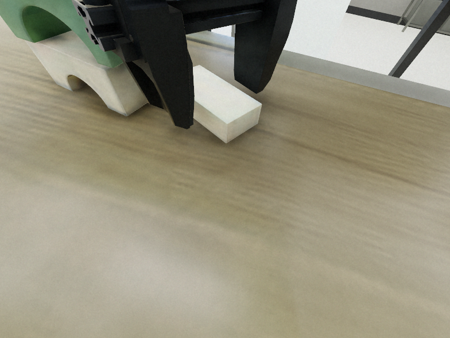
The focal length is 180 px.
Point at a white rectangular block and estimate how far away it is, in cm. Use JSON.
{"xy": [211, 99], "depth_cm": 10.7}
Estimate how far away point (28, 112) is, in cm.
10.6
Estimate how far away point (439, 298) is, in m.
0.073
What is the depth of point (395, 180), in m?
0.107
